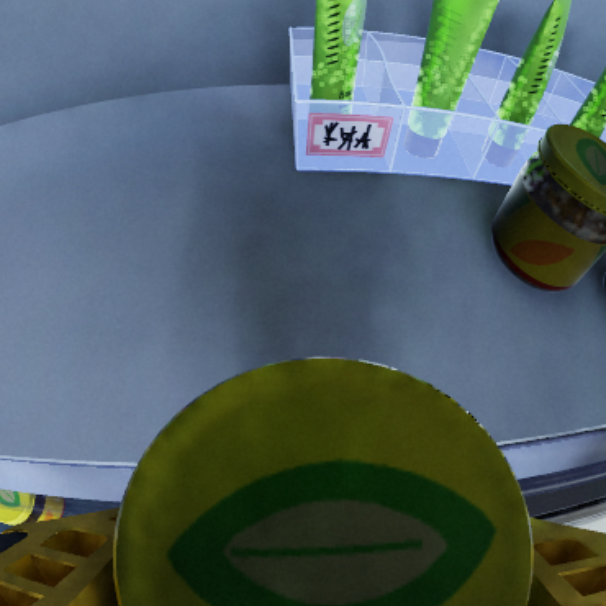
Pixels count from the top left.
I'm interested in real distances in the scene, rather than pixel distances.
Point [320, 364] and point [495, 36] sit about 36.5 cm from each other.
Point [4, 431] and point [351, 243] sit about 21.3 cm from each other.
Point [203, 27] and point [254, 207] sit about 17.5 cm from each other.
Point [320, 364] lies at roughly 6.6 cm from the camera.
